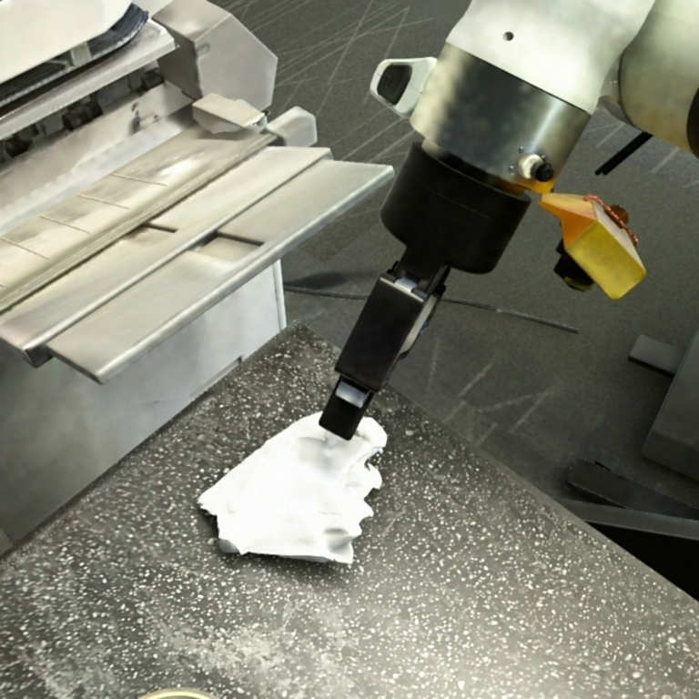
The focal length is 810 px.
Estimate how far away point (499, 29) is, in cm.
39.4
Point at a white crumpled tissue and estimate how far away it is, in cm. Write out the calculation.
Location: (298, 493)
Edges: (223, 476), (369, 491)
Size in pixels = √((369 - 223)² + (491 - 476)²) = 147 px
True size ≈ 9.6 cm
Distance from the camera = focal length × true size / size in pixels = 810 × 9.6 / 147 = 52.9 cm
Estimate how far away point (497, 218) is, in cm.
43.1
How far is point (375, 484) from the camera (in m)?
0.532
